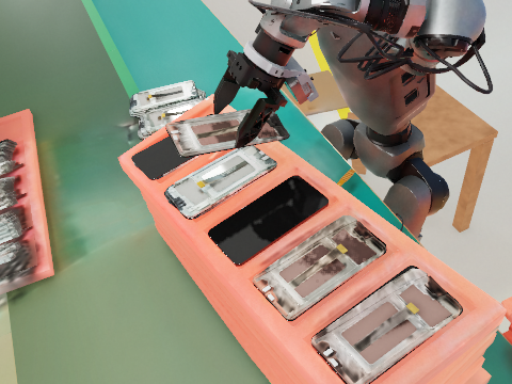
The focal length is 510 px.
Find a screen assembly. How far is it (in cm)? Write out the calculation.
Position in the image: (406, 325)
Edges: (366, 298), (408, 354)
Apparent span = √((408 − 366)² + (354 − 298)²) = 70 px
True span ≈ 7.4 cm
Distance = focal length × true span ÷ apparent span = 510 × 7.4 ÷ 70 = 53.9 cm
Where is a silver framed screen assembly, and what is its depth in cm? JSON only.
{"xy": [202, 131], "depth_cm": 68.5}
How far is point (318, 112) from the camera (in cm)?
232.9
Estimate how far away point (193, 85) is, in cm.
123.1
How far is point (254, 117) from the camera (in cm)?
63.0
